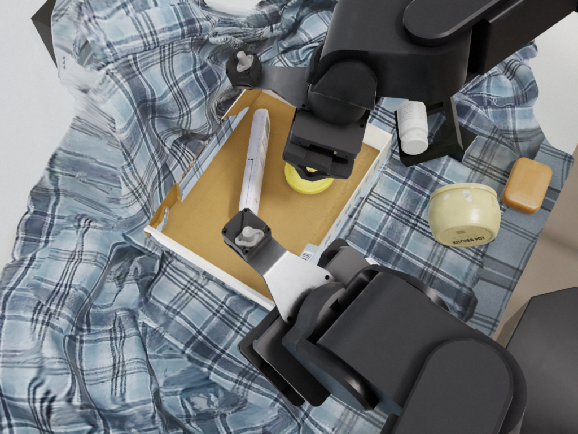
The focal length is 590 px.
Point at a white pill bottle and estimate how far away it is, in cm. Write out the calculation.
Pixel: (410, 117)
Endpoints: (398, 128), (427, 125)
Apparent size = √((427 − 398)² + (128 − 125)²) = 29 px
True size ≈ 3.3 cm
Distance from the camera = focal length × true size / apparent size = 590 × 3.3 / 29 = 67.1 cm
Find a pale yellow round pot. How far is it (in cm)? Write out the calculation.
Pixel: (458, 213)
Endpoints: (427, 215), (500, 215)
Apparent size = 500 − 427 = 73 px
True size ≈ 7.4 cm
Distance from the camera = focal length × true size / apparent size = 590 × 7.4 / 73 = 59.8 cm
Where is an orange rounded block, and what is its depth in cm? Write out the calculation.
Pixel: (519, 185)
Endpoints: (517, 210), (535, 161)
Apparent size = √((535 − 517)² + (210 − 161)²) = 52 px
True size ≈ 6.2 cm
Distance from the camera = focal length × true size / apparent size = 590 × 6.2 / 52 = 70.3 cm
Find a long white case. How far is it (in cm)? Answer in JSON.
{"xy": [253, 195], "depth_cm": 66.5}
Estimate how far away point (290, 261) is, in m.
0.42
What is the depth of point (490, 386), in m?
0.28
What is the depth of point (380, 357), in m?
0.32
